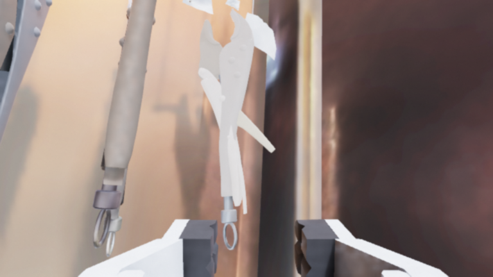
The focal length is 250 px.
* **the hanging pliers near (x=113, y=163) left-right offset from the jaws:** 7.0 cm to the left
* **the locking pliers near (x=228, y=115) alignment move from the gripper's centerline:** 2.1 cm to the left / 4.7 cm up
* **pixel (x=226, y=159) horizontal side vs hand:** left
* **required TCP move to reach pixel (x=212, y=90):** 3.9 cm to the left / 7.2 cm up / 16.8 cm forward
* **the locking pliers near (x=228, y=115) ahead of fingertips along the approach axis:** 15.5 cm
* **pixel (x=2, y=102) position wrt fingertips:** 15.2 cm to the left / 5.4 cm up / 6.4 cm forward
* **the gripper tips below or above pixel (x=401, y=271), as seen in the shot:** above
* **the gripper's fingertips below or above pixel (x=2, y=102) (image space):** below
